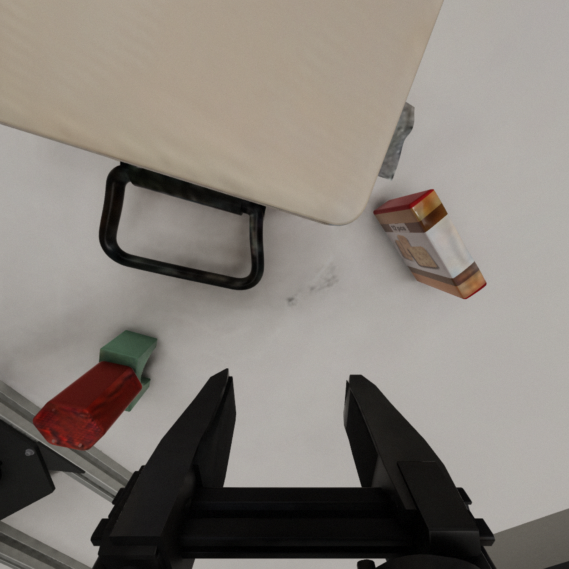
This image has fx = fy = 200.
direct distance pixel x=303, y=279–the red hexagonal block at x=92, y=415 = 0.172 metres
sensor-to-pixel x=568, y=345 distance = 0.203 metres
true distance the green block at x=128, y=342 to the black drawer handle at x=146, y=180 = 0.141 metres
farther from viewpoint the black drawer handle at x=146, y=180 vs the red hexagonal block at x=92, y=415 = The red hexagonal block
